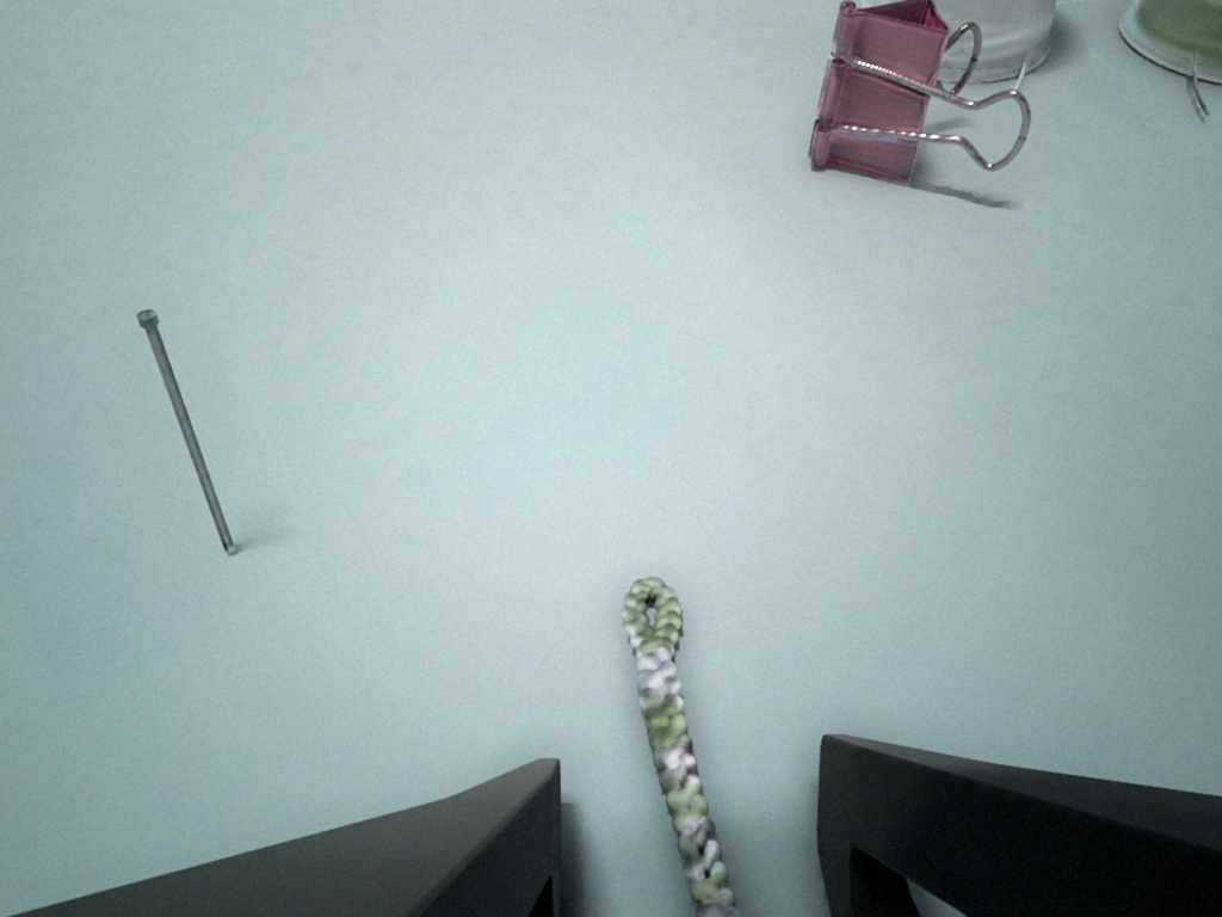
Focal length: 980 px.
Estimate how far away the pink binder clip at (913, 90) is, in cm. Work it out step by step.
Actual span ≈ 4.0 cm
Edges: (824, 76), (1030, 110)
Span in the image = √((1030 − 824)² + (110 − 76)²) = 209 px
Depth = focal length × actual span / span in the image = 980 × 4.0 / 209 = 18.8 cm
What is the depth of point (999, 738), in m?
0.125
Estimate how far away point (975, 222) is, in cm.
19.9
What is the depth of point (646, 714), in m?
0.123
